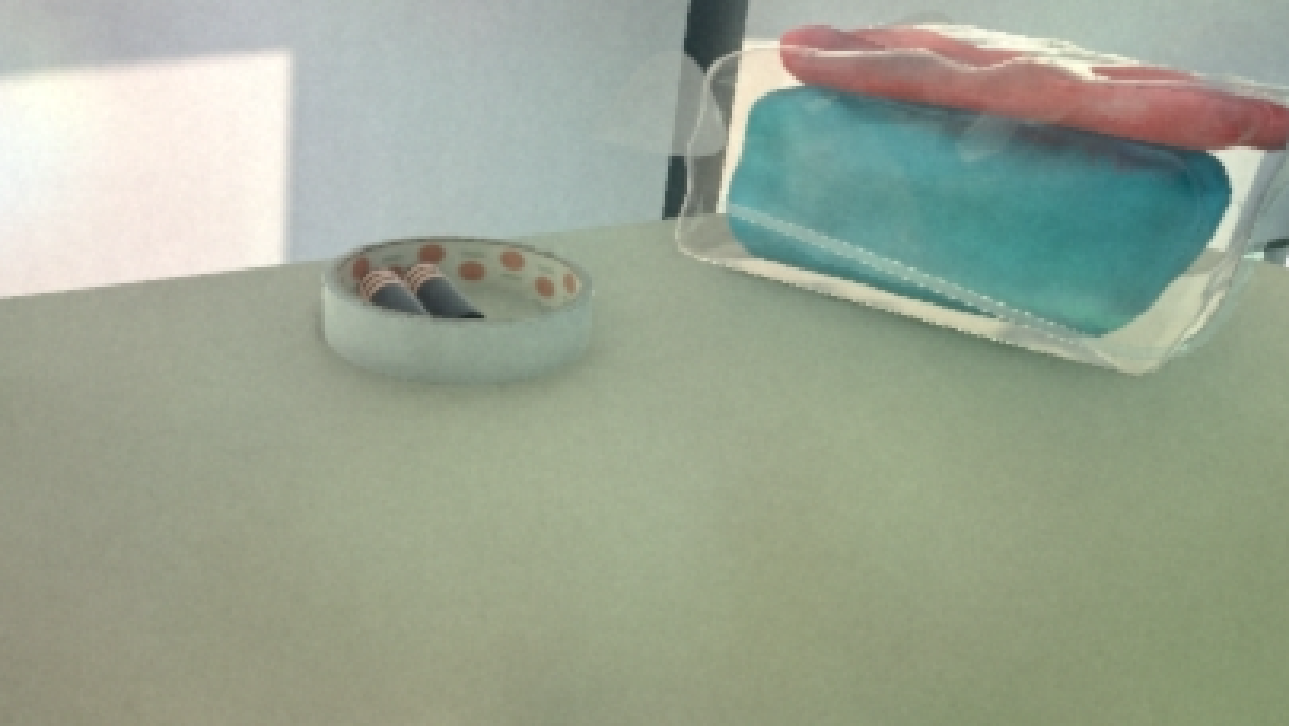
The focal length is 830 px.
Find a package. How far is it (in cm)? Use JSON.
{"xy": [1035, 199], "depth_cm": 26.8}
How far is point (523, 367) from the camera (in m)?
0.241
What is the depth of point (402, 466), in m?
0.195
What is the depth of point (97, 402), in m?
0.209
